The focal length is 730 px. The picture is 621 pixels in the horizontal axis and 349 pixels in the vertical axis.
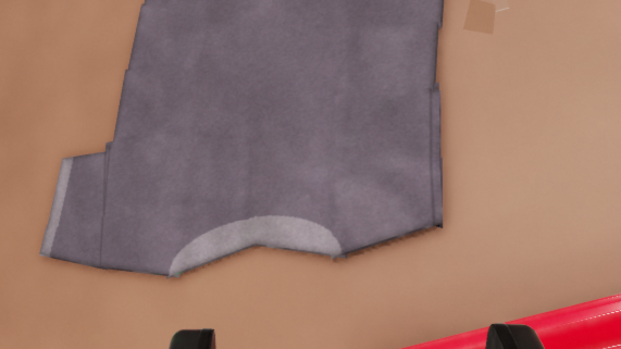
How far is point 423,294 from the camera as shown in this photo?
0.55m

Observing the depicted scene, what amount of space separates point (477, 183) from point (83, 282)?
0.36 metres

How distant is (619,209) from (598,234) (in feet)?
0.07

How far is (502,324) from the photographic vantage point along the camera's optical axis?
0.11 meters

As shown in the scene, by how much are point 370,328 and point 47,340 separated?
306mm

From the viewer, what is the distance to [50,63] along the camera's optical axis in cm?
77.9

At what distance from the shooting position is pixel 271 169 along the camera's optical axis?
2.055 ft

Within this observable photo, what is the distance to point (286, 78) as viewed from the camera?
0.66 m

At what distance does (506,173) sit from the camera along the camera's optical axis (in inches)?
21.94

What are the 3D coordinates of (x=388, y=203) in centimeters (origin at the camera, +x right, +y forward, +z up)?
(6.1, 57.2, -2.3)

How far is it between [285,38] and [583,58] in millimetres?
257

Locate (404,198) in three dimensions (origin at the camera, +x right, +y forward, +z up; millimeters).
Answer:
(73, 569, -19)

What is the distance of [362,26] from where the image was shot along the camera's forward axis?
646 mm

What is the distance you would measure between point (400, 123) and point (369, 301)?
14.7cm

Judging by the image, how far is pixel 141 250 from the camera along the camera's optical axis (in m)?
0.64

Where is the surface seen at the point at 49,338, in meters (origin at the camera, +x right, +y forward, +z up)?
(-0.239, 0.652, -0.150)

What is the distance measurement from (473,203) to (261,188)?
0.588 ft

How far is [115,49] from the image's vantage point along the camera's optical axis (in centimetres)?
75.1
